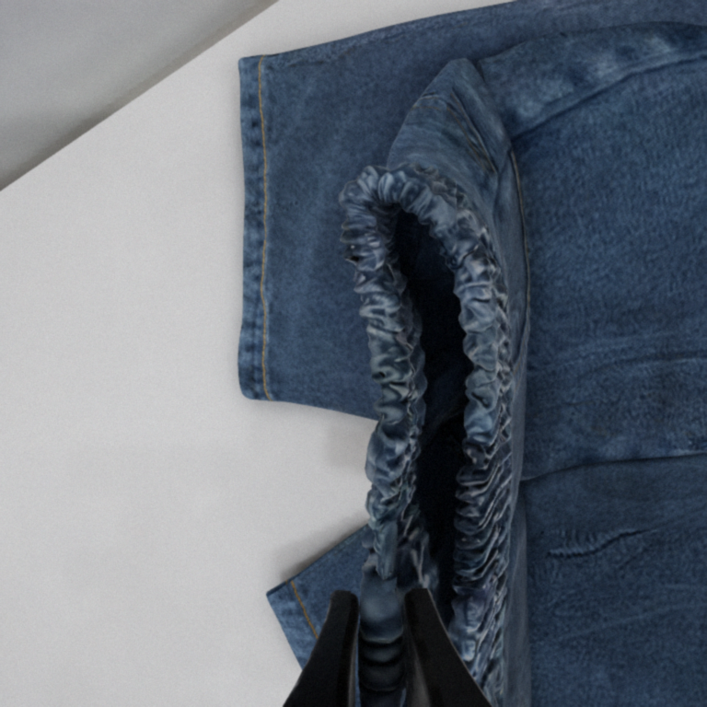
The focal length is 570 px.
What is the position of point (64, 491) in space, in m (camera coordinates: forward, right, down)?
(0.355, -0.179, 0.085)

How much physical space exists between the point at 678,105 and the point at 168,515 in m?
0.325

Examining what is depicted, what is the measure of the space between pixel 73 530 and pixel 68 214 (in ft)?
0.632

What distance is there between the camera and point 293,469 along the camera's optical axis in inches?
12.53

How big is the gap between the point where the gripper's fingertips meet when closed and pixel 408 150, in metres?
0.137

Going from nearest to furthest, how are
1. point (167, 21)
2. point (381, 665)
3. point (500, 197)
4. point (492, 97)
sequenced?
point (381, 665)
point (500, 197)
point (492, 97)
point (167, 21)

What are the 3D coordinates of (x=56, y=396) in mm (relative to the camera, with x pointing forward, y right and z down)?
(350, -181, 26)

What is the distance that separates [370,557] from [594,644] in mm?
172

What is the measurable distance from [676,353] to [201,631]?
11.71 inches

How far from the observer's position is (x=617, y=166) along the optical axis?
0.727ft

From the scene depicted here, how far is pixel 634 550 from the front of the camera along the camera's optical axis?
0.801ft

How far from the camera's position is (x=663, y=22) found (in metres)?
0.227

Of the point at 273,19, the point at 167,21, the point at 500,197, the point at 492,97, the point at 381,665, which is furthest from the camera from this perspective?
the point at 167,21

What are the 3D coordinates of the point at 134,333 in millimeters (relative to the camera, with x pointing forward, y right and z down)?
(334, -127, -12)

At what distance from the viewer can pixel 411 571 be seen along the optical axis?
0.158m

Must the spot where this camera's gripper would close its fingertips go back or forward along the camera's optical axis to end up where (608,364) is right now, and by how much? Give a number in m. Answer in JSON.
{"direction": "forward", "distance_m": 0.090}

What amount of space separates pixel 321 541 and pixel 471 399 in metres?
0.199

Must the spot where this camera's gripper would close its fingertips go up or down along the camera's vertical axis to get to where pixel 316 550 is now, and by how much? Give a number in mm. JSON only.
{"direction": "down", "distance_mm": 43}

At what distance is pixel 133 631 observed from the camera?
35.2cm

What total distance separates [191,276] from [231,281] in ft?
0.081

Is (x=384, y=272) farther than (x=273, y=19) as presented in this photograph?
No

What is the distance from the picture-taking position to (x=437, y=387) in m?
0.202

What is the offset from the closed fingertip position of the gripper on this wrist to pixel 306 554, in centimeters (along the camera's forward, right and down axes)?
(17.9, -3.3, 4.6)

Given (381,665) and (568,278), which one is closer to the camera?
(381,665)

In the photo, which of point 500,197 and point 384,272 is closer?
point 384,272

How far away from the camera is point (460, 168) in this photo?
18.4cm

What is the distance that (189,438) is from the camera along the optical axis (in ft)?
1.088
